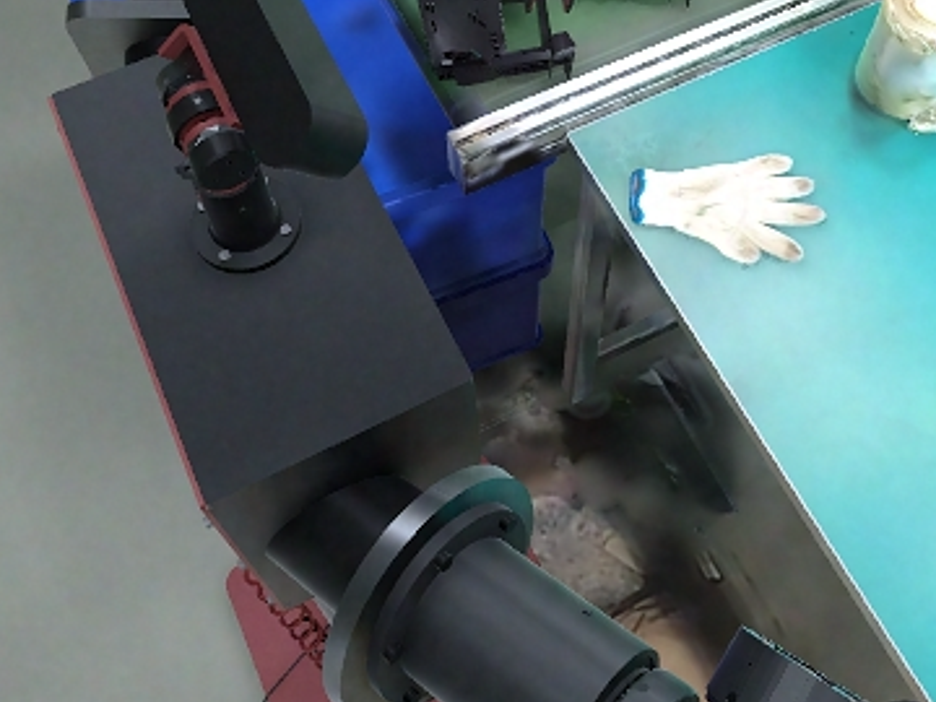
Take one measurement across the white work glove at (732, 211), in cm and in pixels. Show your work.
Actual size ≈ 22.1 cm
Edge pixels: (631, 217), (818, 206)
Size in the image = √((818 - 631)² + (217 - 206)²) = 187 px
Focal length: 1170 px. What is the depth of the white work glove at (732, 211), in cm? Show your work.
Distance from the camera = focal length · actual size / size in the image = 1170 · 22.1 / 187 = 138.3 cm
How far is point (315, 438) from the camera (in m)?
0.66
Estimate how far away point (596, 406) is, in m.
2.09
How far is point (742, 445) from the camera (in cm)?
205.8
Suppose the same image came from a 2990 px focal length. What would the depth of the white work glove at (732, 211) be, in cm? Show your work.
Distance from the camera = focal length · actual size / size in the image = 2990 · 22.1 / 187 = 353.4 cm
